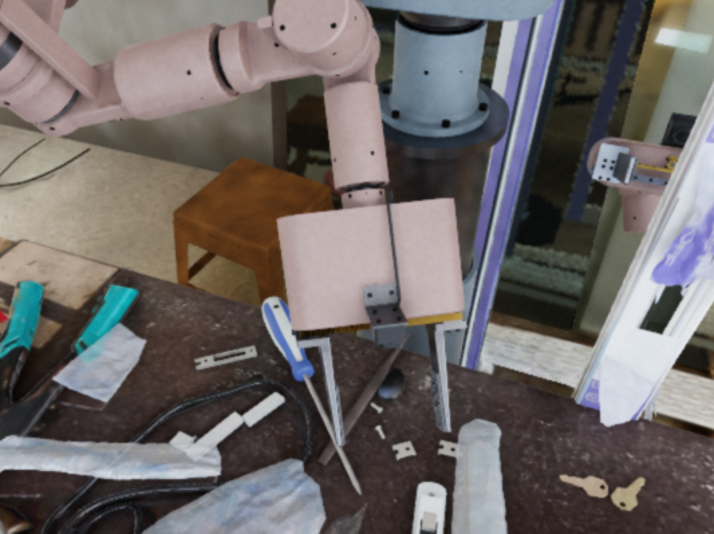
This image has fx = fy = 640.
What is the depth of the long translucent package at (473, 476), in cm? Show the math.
Physical size ≈ 4.3 cm
Edge pixels: (455, 476), (502, 476)
Size in pixels = 502 - 455 = 47 px
Depth = focal length × physical size / size in pixels = 640 × 4.3 / 47 = 58.6 cm
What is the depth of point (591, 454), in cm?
63.6
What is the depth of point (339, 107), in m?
0.536
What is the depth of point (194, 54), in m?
0.530
